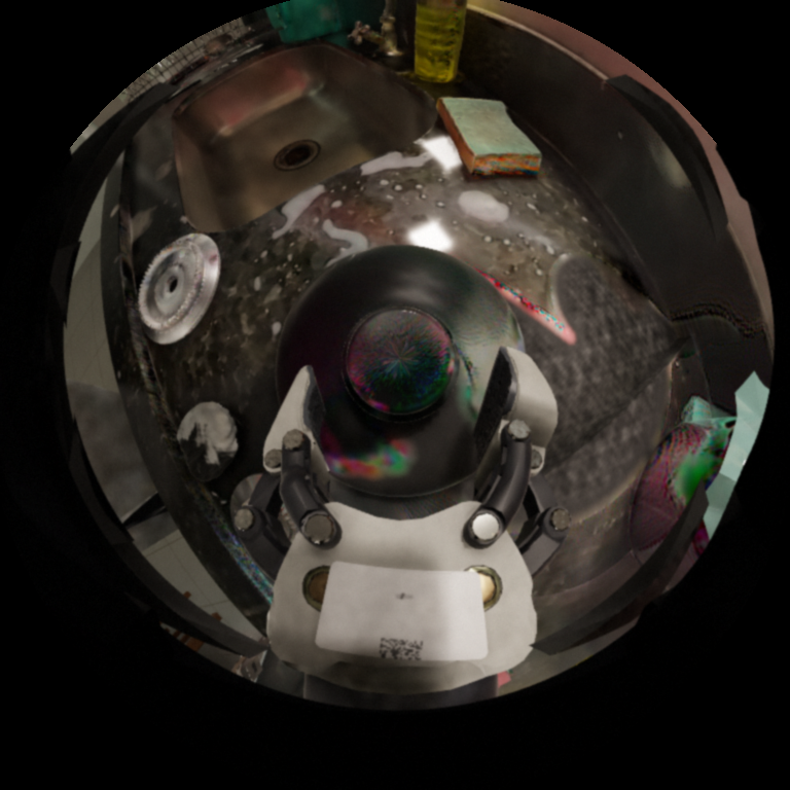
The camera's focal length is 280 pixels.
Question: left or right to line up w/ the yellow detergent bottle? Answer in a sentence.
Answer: It's right for the yellow detergent bottle.

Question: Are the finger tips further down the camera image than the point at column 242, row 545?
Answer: No.

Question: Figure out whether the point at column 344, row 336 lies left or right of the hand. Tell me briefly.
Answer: Should be left.

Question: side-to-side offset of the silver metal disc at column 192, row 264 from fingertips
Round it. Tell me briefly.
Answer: About 7 inches left, I think.

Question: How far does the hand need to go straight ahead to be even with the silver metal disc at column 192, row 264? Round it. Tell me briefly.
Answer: Still 4 inches.

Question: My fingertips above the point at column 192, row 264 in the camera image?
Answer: No.

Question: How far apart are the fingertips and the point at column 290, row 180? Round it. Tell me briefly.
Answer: approx 17 inches

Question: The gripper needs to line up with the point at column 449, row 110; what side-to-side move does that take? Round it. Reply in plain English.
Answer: 2 inches right to line up with the point at column 449, row 110.

